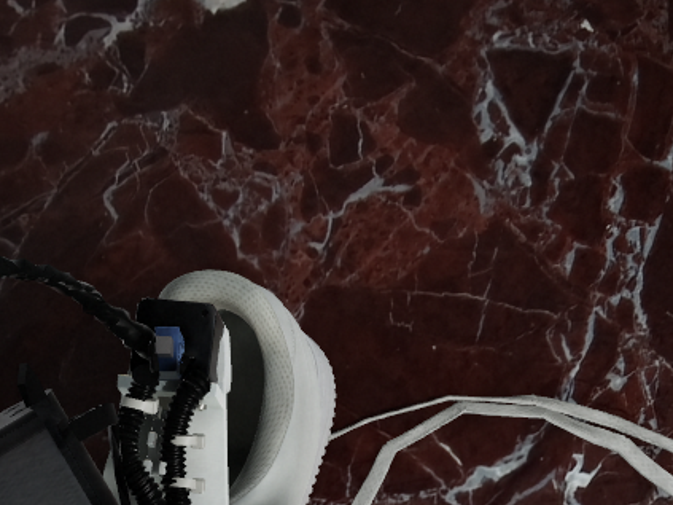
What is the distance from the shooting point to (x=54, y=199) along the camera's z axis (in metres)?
1.772

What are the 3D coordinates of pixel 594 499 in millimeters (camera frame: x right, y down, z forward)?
(111, 106, 1719)

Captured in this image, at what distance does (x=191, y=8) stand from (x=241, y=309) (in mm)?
256

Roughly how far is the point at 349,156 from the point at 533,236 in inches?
3.53

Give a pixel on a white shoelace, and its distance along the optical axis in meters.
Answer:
[422, 430], 1.728 meters

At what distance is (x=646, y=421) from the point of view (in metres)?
1.730

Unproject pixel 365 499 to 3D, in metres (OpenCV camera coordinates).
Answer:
(0.012, 0.106, 1.718)

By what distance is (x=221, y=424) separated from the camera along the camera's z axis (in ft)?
5.025

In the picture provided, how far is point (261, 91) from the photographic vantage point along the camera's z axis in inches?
70.35

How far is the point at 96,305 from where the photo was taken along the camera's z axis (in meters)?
1.501

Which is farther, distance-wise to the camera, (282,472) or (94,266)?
(94,266)

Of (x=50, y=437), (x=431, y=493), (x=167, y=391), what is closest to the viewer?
(x=50, y=437)

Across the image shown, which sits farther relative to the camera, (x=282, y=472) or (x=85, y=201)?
(x=85, y=201)

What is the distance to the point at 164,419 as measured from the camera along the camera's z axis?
4.926ft

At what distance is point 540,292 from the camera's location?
1.751 m

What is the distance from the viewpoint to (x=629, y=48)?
5.870ft

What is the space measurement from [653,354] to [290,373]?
0.214 meters

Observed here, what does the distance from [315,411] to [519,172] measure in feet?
0.627
